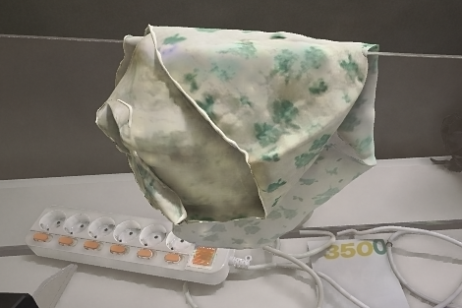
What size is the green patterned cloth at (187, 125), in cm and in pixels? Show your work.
Actual size ≈ 13.2 cm
Endpoints: (95, 121), (334, 133)
Size in pixels = sqrt((334 - 95)^2 + (133 - 121)^2) = 239 px
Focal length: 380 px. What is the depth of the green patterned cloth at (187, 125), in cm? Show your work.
Distance from the camera = focal length * actual size / size in pixels = 380 * 13.2 / 239 = 21.0 cm
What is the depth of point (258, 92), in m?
0.20
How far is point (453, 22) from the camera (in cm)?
57.9
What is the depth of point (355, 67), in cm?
19.6
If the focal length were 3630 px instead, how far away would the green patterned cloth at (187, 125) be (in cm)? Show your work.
Distance from the camera = focal length * actual size / size in pixels = 3630 * 13.2 / 239 = 200.5 cm
